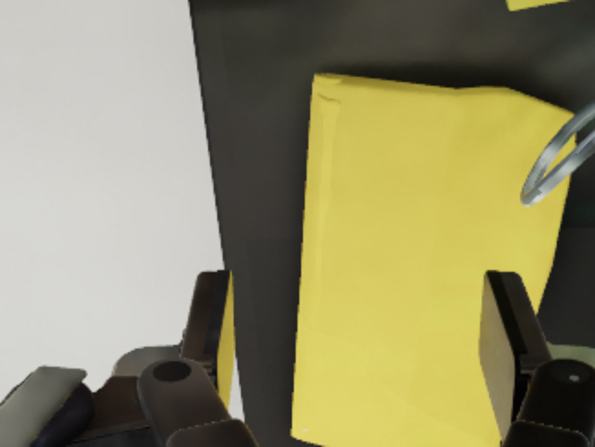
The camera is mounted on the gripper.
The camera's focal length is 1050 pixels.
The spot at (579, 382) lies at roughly 17.1 centimeters from the camera.
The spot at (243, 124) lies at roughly 35.2 centimeters from the camera.
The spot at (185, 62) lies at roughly 116.9 centimeters from the camera.
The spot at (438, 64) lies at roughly 33.6 centimeters from the camera.
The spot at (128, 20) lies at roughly 113.7 centimeters from the camera.
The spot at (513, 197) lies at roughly 35.2 centimeters from the camera.
